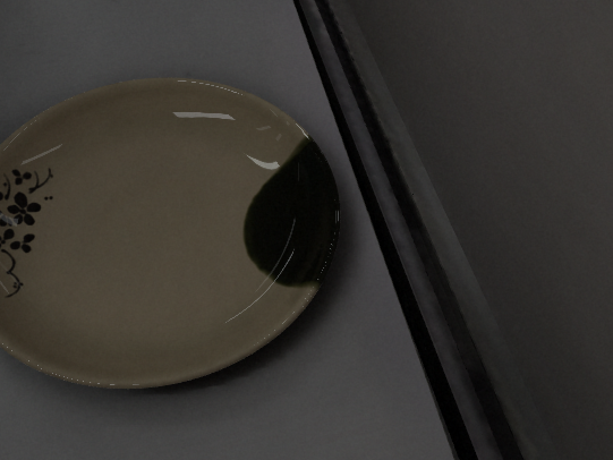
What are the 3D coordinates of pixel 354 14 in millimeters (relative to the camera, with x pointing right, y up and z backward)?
(31, 141, -429)

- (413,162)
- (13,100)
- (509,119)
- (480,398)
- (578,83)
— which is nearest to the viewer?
(578,83)

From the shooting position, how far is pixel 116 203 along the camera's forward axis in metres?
0.275

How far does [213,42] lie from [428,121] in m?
0.120

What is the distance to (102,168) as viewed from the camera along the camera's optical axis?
286mm

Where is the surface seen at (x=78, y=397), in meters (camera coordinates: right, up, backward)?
(-0.081, -0.060, -0.233)

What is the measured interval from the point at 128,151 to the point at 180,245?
0.057 m

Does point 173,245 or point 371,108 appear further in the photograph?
point 371,108

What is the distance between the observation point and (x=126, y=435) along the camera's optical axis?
0.226 meters

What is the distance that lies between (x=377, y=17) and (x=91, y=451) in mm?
284

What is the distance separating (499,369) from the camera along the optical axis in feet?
0.951

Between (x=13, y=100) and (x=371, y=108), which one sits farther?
(x=371, y=108)

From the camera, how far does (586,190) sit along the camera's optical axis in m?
0.219

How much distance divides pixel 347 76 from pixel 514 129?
0.171 m

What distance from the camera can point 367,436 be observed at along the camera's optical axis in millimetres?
228

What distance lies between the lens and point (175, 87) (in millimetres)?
302

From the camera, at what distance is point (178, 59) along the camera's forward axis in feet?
1.100
